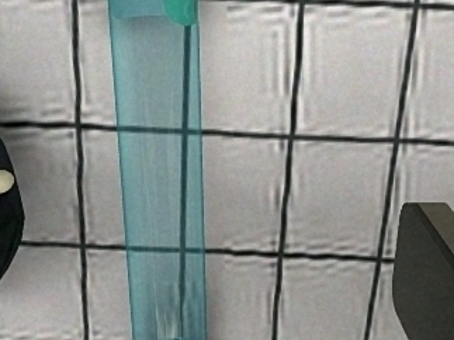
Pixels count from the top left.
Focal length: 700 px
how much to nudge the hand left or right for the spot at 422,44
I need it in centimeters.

8.2 cm to the right

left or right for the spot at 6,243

left

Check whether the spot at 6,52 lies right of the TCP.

no

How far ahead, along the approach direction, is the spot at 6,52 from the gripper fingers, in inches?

4.8 in

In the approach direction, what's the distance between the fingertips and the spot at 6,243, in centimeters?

7.9 cm

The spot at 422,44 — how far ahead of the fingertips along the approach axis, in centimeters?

12.2 cm

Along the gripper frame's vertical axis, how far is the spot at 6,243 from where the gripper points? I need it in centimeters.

4.2 cm down

